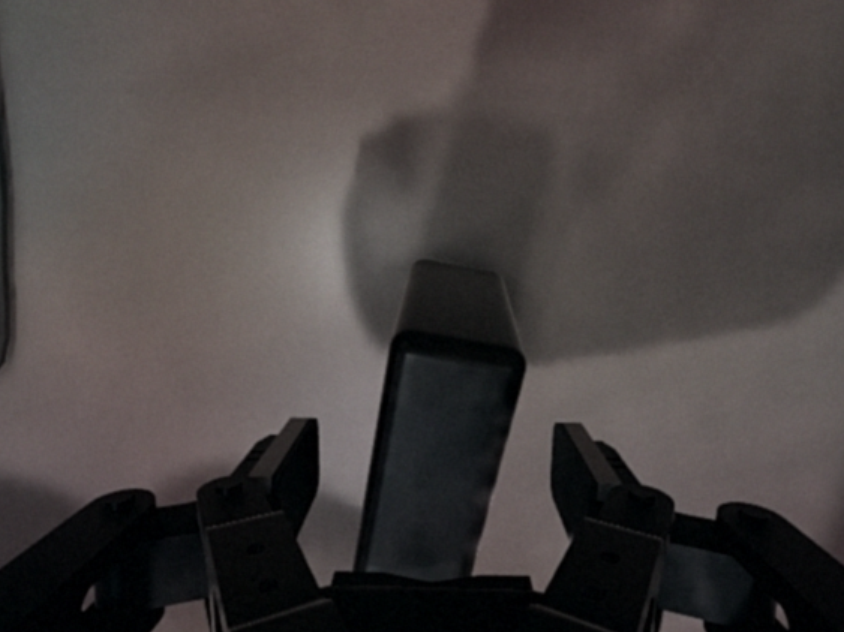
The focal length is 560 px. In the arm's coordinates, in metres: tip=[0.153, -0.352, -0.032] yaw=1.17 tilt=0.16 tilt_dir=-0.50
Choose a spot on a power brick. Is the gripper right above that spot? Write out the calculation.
Power brick: at (454, 313)
Going straight down, the gripper lands at: (436, 437)
Error right in the picture ≈ 0.004 m
Error up in the picture ≈ 0.029 m
Picture right, in the arm's axes = (cos(yaw), sin(yaw)) = (cos(1.17), sin(1.17)) = (0.390, 0.921)
Picture up, in the arm's axes = (-sin(yaw), cos(yaw)) = (-0.921, 0.390)
Move = error right * picture right + error up * picture up = 0.004 * (0.390, 0.921) + 0.029 * (-0.921, 0.390) = (-0.025, 0.015) m
Goal = tip + move = (0.153, -0.352) + (-0.025, 0.015) = (0.128, -0.337) m
Length of the move = sqrt((-0.025)^2 + 0.015^2) = 0.029 m
Lined up (within 0.02 m)? 0.029 >= 0.02, so no
